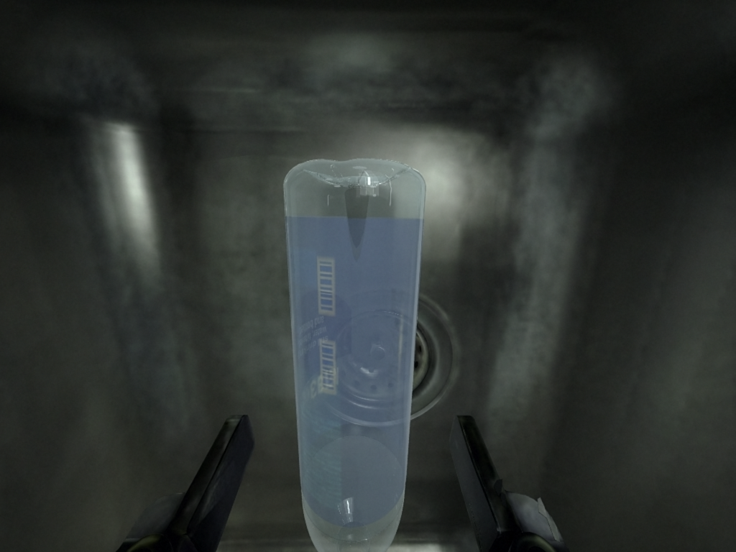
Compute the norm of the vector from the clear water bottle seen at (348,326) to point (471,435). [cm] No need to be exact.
About 6 cm
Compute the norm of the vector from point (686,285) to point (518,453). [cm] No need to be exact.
About 16 cm
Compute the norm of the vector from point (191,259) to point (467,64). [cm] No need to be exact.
About 20 cm
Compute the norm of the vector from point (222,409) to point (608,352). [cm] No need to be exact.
About 26 cm
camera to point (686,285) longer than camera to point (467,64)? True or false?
False
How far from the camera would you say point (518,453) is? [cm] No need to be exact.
About 20 cm
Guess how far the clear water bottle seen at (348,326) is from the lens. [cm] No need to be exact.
About 11 cm
